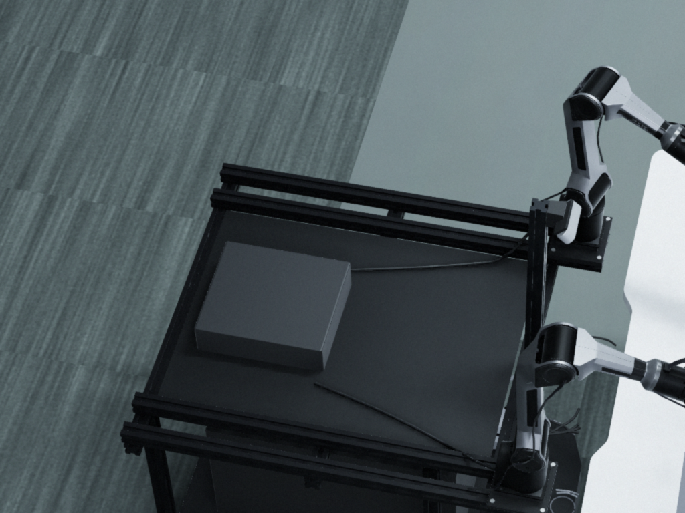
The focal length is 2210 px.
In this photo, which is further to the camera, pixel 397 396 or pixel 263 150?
pixel 263 150

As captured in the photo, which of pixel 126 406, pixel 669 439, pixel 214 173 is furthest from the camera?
pixel 214 173

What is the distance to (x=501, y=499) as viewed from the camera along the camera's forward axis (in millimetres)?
4103

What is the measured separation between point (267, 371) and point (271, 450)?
0.682 feet

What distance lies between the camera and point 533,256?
406.1cm

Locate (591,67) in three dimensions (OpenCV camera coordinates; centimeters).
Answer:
(66.0, -50.1, 586.5)

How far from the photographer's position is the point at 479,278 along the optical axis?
4.48m

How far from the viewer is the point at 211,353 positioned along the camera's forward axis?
4.39 m

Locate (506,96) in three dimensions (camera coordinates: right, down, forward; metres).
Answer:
(0.431, -0.421, 5.811)

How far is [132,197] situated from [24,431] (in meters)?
0.75

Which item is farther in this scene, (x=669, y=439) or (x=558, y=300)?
(x=558, y=300)

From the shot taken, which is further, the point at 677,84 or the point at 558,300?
the point at 677,84

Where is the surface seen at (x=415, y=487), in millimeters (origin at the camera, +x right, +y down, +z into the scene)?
(137, 432, 4137)

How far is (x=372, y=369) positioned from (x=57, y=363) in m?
1.22

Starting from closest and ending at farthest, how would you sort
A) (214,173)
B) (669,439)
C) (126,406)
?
1. (669,439)
2. (126,406)
3. (214,173)

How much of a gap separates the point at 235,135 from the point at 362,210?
1.394ft

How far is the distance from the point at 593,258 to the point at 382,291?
16.89 inches

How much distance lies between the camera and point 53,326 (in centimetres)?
538.8

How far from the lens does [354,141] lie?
5.73 m

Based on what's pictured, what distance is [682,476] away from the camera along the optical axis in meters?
3.46

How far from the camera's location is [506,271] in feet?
14.72

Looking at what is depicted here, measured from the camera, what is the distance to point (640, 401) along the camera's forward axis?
4.26 metres

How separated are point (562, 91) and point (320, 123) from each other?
642 millimetres
